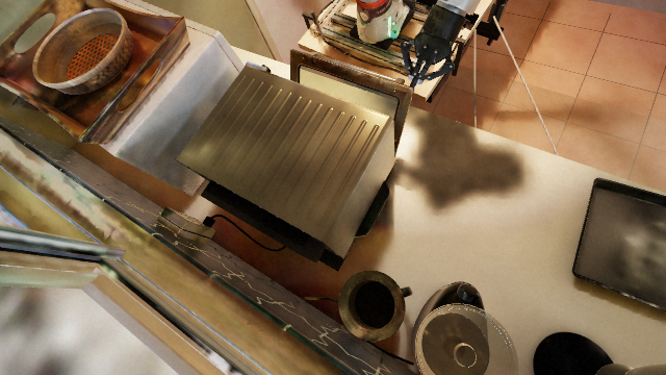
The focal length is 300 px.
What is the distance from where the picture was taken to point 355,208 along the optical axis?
661 mm

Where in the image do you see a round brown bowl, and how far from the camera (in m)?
(92, 59), 0.793 m

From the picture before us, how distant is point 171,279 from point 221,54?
57.6 cm

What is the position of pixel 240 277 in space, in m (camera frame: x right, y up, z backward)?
(-0.190, -0.185, -0.616)

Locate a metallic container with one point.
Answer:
[377,320]

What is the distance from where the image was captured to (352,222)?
0.69m

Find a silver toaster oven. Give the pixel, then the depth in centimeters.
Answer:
[317,134], 64.4 centimeters

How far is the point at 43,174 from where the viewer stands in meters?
0.66

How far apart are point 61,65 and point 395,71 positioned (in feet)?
3.40

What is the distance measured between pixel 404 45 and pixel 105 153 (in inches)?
43.46

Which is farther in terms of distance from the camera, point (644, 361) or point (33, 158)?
point (33, 158)

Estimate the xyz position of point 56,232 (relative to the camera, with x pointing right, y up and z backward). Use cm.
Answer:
(-55.0, -9.0, -59.6)

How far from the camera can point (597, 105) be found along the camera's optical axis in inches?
68.59

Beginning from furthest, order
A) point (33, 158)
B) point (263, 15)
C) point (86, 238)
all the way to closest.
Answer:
point (263, 15), point (33, 158), point (86, 238)

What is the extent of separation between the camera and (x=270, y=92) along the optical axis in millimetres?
713

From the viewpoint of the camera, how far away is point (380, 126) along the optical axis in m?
0.62

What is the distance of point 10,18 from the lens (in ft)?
2.86

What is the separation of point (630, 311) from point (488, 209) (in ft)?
1.11

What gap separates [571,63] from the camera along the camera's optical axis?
1869 mm

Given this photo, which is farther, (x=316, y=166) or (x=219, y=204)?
(x=219, y=204)
